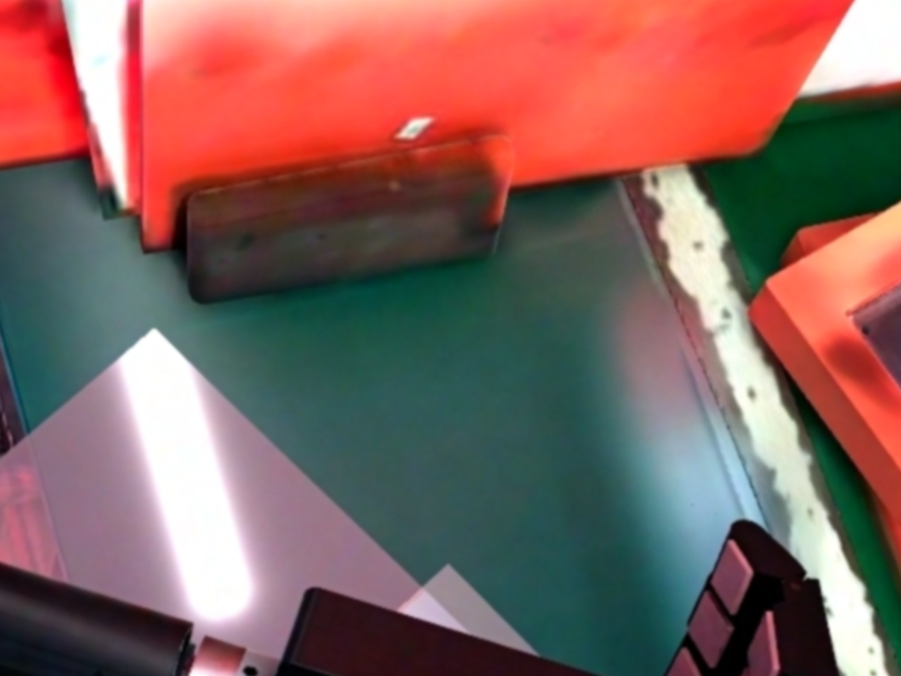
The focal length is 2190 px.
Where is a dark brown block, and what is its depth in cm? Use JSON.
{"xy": [363, 198], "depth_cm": 101.6}
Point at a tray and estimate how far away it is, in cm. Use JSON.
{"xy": [886, 458], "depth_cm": 100.7}
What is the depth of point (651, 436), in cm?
106.4
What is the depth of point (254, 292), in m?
1.061
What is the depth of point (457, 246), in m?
1.069
